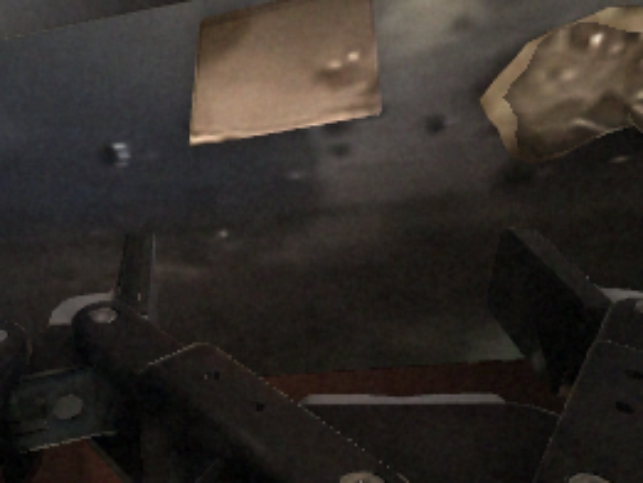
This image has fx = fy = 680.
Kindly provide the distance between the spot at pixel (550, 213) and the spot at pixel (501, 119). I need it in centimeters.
6.4 centimeters

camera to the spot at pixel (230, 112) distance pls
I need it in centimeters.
23.6 centimeters

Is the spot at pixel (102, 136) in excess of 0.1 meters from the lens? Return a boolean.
True

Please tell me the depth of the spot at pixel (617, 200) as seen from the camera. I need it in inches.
11.9 inches

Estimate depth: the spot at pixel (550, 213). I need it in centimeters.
30.5 centimeters

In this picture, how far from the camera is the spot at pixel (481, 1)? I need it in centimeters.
21.9 centimeters

